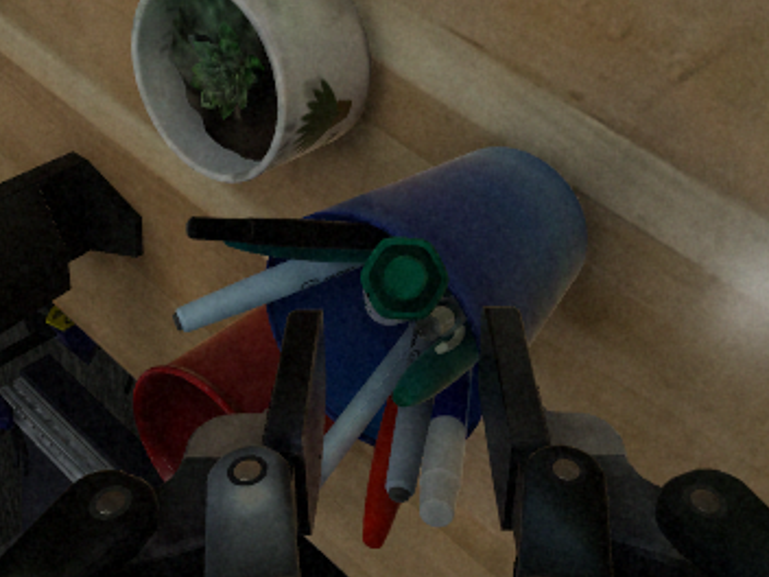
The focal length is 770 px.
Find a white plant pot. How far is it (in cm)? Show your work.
Pixel: (250, 95)
Edge pixels: (144, 106), (355, 7)
Size in pixels = √((355 − 144)² + (106 − 7)²) = 233 px
Real size ≈ 9.4 cm
Distance = focal length × real size ÷ size in pixels = 770 × 9.4 ÷ 233 = 31.1 cm
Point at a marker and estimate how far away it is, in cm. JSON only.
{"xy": [451, 416], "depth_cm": 21.2}
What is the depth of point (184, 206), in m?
0.42
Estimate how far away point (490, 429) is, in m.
0.14
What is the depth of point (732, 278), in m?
0.26
